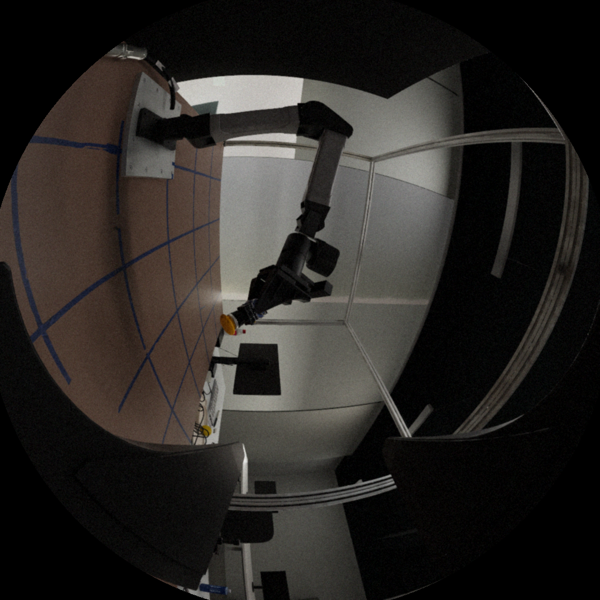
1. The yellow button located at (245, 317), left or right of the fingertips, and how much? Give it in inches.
left by 3.9 inches
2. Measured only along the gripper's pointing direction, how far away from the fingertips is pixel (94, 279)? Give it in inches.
~7.2 inches
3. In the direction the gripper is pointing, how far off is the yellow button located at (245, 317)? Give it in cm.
~26.9 centimeters
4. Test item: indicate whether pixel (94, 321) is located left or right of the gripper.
left
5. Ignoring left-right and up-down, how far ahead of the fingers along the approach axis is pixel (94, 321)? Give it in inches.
~6.7 inches
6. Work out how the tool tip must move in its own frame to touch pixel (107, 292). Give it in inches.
left by 14.7 inches, up by 2.1 inches, forward by 8.6 inches
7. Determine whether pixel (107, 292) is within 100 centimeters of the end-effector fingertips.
yes
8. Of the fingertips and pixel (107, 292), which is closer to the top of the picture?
pixel (107, 292)
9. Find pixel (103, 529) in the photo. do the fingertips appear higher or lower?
higher
